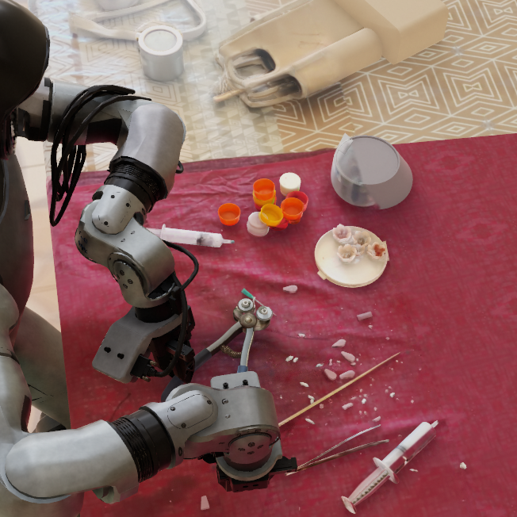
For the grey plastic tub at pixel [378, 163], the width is 0.116 metres.
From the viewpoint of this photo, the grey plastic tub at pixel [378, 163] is 1.251 metres away.
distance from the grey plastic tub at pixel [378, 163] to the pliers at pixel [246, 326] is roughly 0.304 metres
